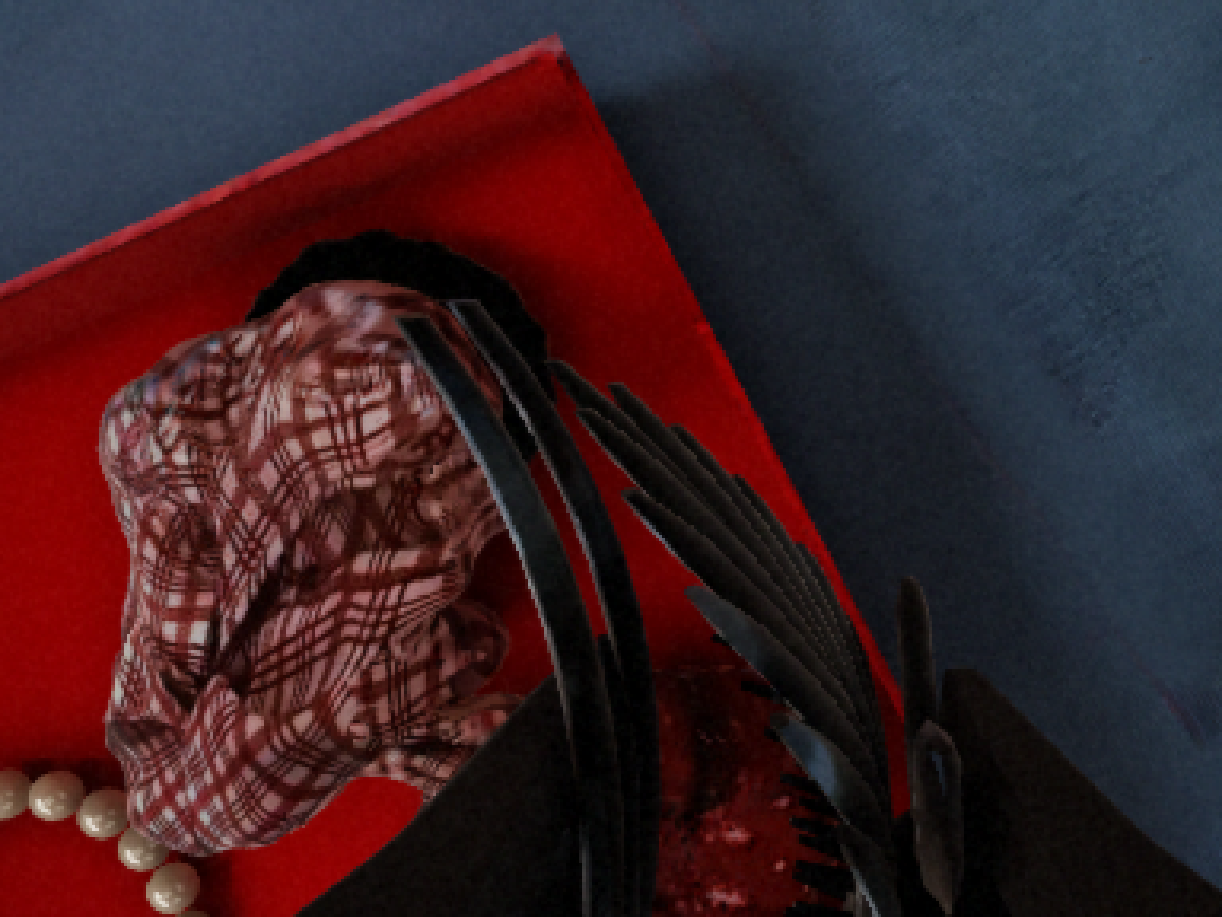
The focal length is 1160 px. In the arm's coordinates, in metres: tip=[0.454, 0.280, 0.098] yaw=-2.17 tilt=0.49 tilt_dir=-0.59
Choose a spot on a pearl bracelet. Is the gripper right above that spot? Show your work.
Pearl bracelet: at (97, 823)
Going straight down, the gripper lands at: (759, 555)
Offset right in the picture ≈ -0.124 m
Offset up in the picture ≈ -0.049 m
Picture right, in the arm's axes = (cos(yaw), sin(yaw)) = (cos(-2.17), sin(-2.17)) = (-0.564, -0.826)
Picture up, in the arm's axes = (-sin(yaw), cos(yaw)) = (0.826, -0.564)
Move = offset right × picture right + offset up × picture up = -0.124 × (-0.564, -0.826) + (-0.049) × (0.826, -0.564) = (0.029, 0.130) m
Goal = tip + move = (0.454, 0.280) + (0.029, 0.130) = (0.483, 0.410) m
Length of the move = √(0.029² + 0.130²) = 0.133 m
Lined up (within 0.02 m)? 0.133 ≥ 0.02, so no
